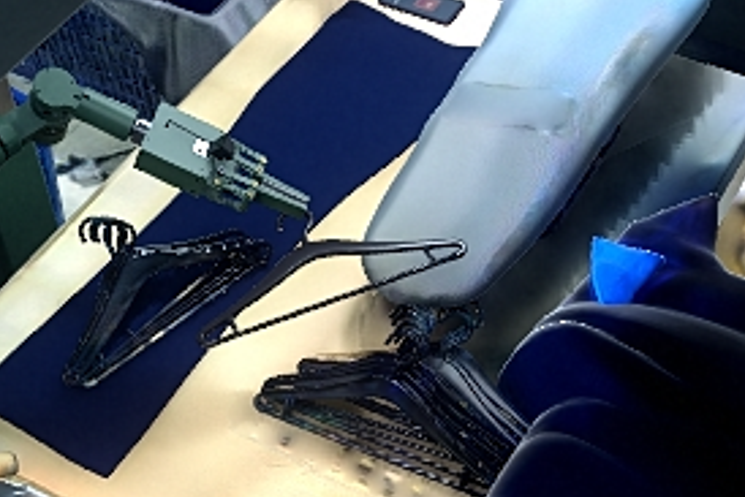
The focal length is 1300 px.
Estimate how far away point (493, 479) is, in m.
1.736
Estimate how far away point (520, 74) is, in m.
1.987
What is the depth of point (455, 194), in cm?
188.5
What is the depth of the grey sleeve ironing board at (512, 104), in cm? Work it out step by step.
Actual size ≈ 27.7 cm
Endpoints: (462, 70), (600, 164)
Apparent size = √((600 - 462)² + (164 - 70)²) = 167 px
Distance = focal length · actual size / apparent size = 1300 · 27.7 / 167 = 215.6 cm
